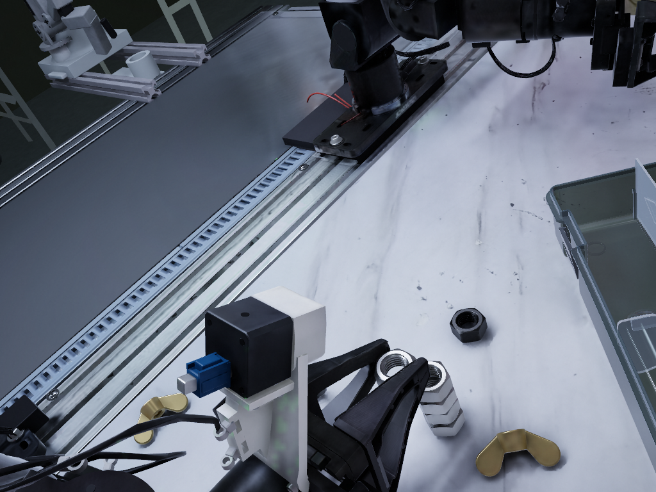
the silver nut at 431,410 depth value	0.375 m
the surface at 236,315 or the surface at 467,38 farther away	The surface at 467,38
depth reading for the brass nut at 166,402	0.480 m
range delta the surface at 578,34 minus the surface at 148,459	0.245 m
